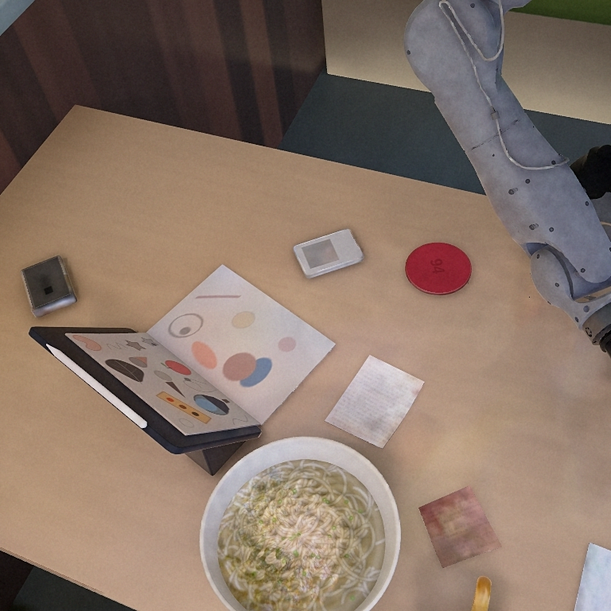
**Question:** Please report the distance between the lens and the spot at pixel [127, 190].
(A) 3190 mm
(B) 1202 mm
(C) 5198 mm
(D) 1958 mm
**Answer:** (B) 1202 mm

**Question:** whats closer to the camera the white bowl near [332, 546] or the red round coaster near [442, 272]
(A) the white bowl
(B) the red round coaster
**Answer:** (A) the white bowl

**Question:** I'd like the distance from the camera to the white stylus near [126, 410].
(A) 1569 mm
(B) 3102 mm
(C) 793 mm
**Answer:** (C) 793 mm

**Question:** Can you tell how far the small dark grey box near [56, 292] is from the camera?
(A) 1067 mm
(B) 513 mm
**Answer:** (A) 1067 mm

